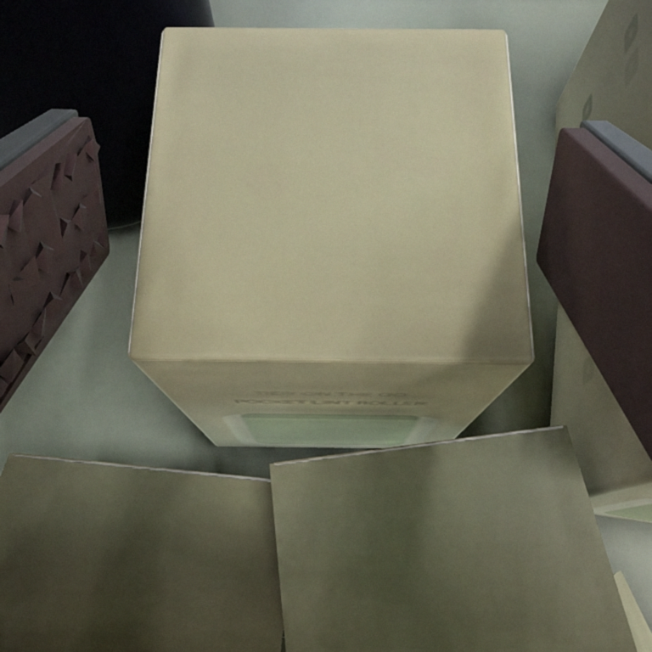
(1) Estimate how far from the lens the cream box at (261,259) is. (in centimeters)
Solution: Approximately 8.8 centimeters.
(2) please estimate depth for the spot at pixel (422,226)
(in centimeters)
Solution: Depth: 8.9 centimeters.
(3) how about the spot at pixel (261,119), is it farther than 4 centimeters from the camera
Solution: Yes.
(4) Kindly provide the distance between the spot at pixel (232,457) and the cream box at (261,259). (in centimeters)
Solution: 7.2 centimeters
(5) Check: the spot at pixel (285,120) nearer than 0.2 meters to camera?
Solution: Yes.
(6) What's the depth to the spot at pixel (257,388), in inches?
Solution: I'd estimate 3.8 inches.
